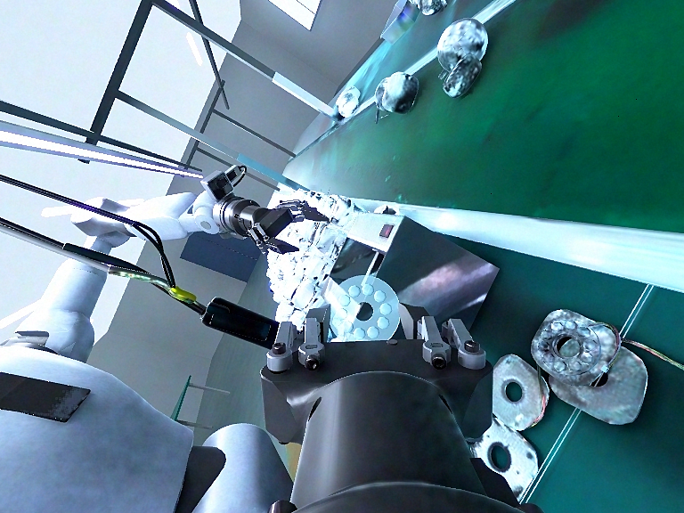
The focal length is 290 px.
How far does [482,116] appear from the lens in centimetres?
50.2

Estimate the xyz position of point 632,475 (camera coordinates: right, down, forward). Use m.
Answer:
(0.192, 0.144, 0.192)

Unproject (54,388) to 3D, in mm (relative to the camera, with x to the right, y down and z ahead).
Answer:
(-394, 182, 400)

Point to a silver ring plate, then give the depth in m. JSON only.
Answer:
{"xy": [589, 354], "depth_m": 0.226}

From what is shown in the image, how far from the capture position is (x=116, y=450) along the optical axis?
39.1 centimetres

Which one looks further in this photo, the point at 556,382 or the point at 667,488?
the point at 556,382

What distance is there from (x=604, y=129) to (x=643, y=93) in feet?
0.128

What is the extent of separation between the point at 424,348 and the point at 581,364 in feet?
0.643

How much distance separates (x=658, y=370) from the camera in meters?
0.201

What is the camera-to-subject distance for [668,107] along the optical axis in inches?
10.25

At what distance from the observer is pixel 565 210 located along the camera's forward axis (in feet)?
1.001

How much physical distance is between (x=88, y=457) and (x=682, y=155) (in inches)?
27.15

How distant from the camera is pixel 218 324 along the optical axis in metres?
0.345

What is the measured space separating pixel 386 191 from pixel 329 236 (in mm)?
198

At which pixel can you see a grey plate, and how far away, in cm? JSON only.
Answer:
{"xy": [631, 392], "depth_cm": 20.3}

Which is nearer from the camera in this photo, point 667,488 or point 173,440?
point 667,488

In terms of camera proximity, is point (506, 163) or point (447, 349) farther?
point (506, 163)

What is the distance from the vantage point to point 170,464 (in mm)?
432

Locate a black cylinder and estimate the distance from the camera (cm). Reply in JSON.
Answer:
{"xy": [226, 313], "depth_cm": 35.0}

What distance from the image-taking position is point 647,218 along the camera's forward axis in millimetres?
241
